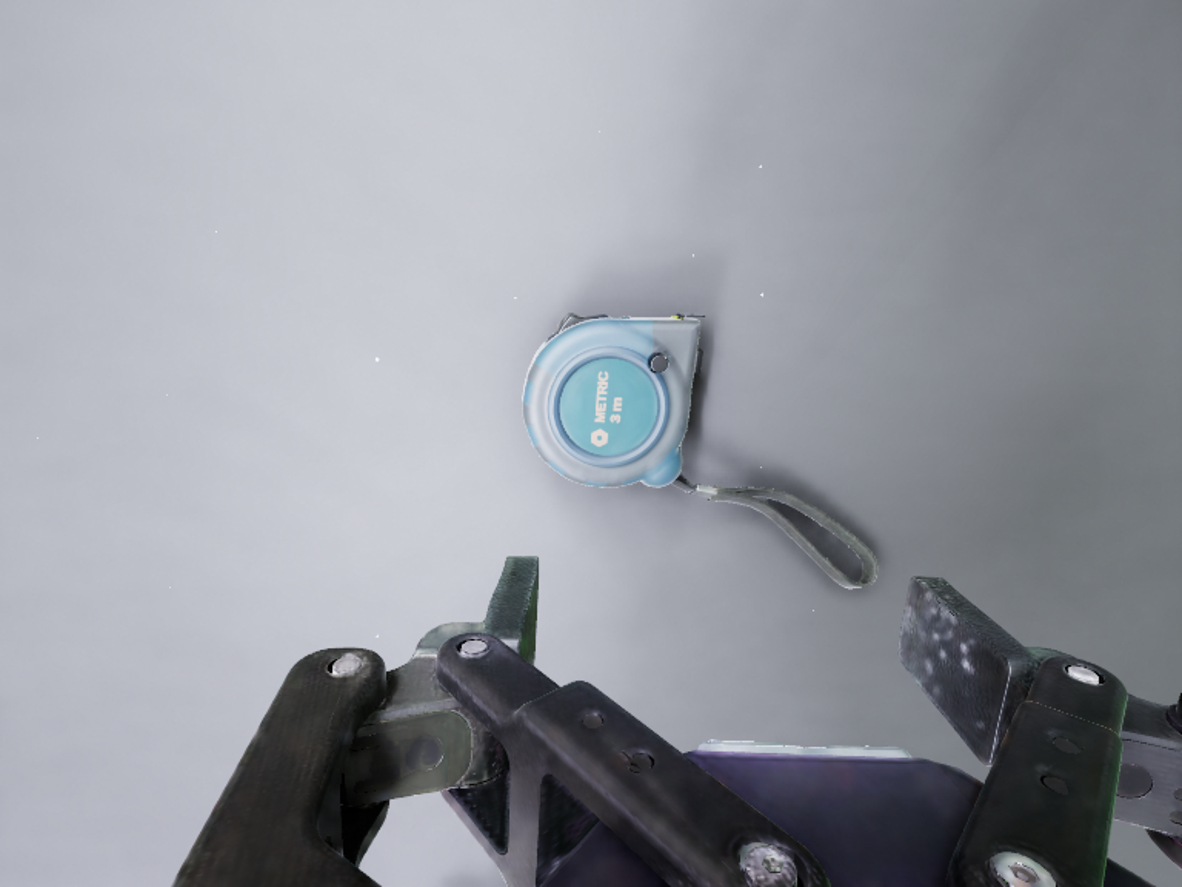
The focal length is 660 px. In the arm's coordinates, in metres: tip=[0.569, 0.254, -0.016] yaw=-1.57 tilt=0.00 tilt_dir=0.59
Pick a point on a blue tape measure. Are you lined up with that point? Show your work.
Blue tape measure: pixel (594, 407)
Going straight down, the gripper lands at: (671, 481)
Error right in the picture: about -0.030 m
Error up in the picture: about 0.029 m
Picture right, in the arm's axes = (cos(yaw), sin(yaw)) = (cos(-1.57), sin(-1.57)) = (0.001, -1.000)
Picture up, in the arm's axes = (-sin(yaw), cos(yaw)) = (1.000, 0.001)
Move = error right * picture right + error up * picture up = -0.030 * (0.001, -1.000) + 0.029 * (1.000, 0.001) = (0.029, 0.030) m
Target = tip + move = (0.569, 0.254) + (0.029, 0.030) = (0.598, 0.284) m
Distance to move = sqrt(0.029^2 + 0.030^2) = 0.042 m
Lined up (within 0.02 m)? 0.042 >= 0.02, so no
